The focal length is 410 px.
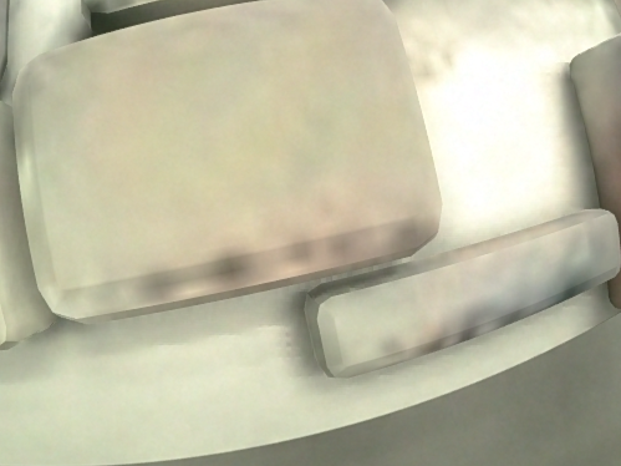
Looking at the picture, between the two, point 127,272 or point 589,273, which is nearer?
point 127,272

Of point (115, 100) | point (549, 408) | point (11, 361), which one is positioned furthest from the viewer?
point (549, 408)

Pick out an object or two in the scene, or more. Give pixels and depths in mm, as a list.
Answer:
- beige rounded block [229, 102]: 76 mm

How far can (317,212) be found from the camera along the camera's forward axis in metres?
0.079

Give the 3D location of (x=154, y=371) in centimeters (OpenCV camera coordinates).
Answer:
(-4.3, 3.9, 10.4)

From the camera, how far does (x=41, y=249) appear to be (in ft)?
0.236

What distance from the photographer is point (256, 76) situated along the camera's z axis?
0.077 meters

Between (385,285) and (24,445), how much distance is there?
124 millimetres

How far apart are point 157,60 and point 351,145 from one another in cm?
4.3

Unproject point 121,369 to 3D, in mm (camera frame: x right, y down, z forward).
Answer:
(-53, 39, 103)

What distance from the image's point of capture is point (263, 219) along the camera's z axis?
0.255 feet

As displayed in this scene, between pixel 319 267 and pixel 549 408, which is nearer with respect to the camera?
pixel 319 267

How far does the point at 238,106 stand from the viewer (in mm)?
76

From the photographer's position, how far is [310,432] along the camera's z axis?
0.111 meters

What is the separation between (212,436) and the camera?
107 millimetres

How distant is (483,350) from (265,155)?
0.303ft

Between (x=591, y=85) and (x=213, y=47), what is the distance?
12.2cm

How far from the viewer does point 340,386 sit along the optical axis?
0.368 ft
